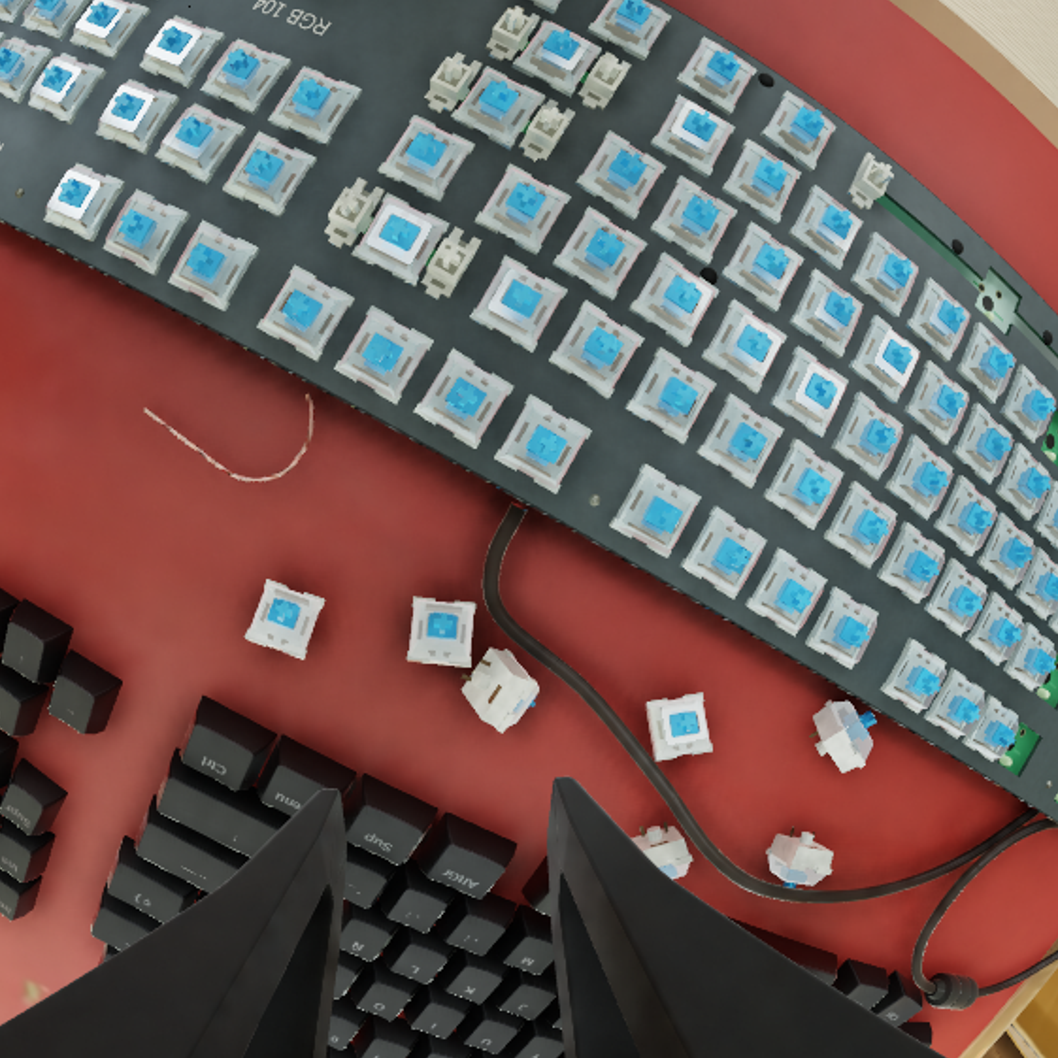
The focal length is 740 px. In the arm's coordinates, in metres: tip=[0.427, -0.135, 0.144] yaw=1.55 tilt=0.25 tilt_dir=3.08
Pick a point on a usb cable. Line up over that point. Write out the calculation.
Usb cable: at (936, 992)
Going straight down, the gripper lands at: (449, 661)
Offset right in the image ≈ 0.179 m
Offset up in the image ≈ -0.134 m
Image right, in the arm's axes = (cos(yaw), sin(yaw)) = (cos(1.55), sin(1.55)) = (0.021, 1.000)
Image up, in the arm's axes = (-sin(yaw), cos(yaw)) = (-1.000, 0.021)
Move = offset right * image right + offset up * image up = 0.179 * (0.021, 1.000) + (-0.134) * (-1.000, 0.021) = (0.138, 0.176) m
Target = tip + move = (0.427, -0.135) + (0.138, 0.176) = (0.565, 0.041) m
Length of the move = sqrt(0.138^2 + 0.176^2) = 0.224 m
Lined up already (within 0.02 m)? 0.224 >= 0.02, so no
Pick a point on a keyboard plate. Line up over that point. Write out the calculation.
Keyboard plate: at (423, 97)
Going straight down, the gripper lands at: (449, 661)
Offset right in the image ≈ -0.008 m
Offset up in the image ≈ 0.134 m
Image right, in the arm's axes = (cos(yaw), sin(yaw)) = (cos(1.55), sin(1.55)) = (0.021, 1.000)
Image up, in the arm's axes = (-sin(yaw), cos(yaw)) = (-1.000, 0.021)
Move = offset right * image right + offset up * image up = -0.008 * (0.021, 1.000) + 0.134 * (-1.000, 0.021) = (-0.134, -0.005) m
Target = tip + move = (0.427, -0.135) + (-0.134, -0.005) = (0.293, -0.140) m
Length of the move = sqrt((-0.134)^2 + (-0.005)^2) = 0.134 m
Lined up already (within 0.02 m)? 0.134 >= 0.02, so no
